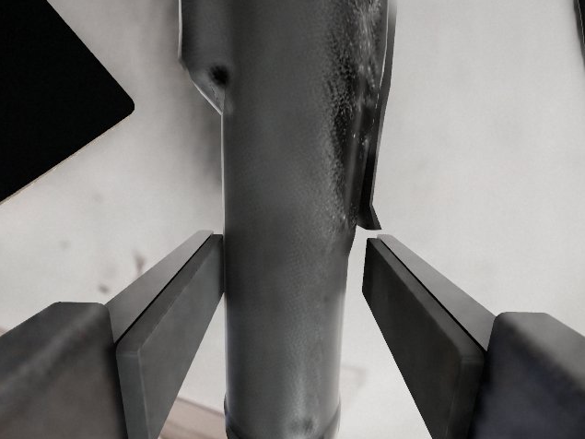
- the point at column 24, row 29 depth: 9.7 cm
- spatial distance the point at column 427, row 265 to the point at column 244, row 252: 4.1 cm
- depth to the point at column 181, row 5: 6.1 cm
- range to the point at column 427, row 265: 6.3 cm
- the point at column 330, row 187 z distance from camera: 6.4 cm
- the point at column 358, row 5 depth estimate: 6.0 cm
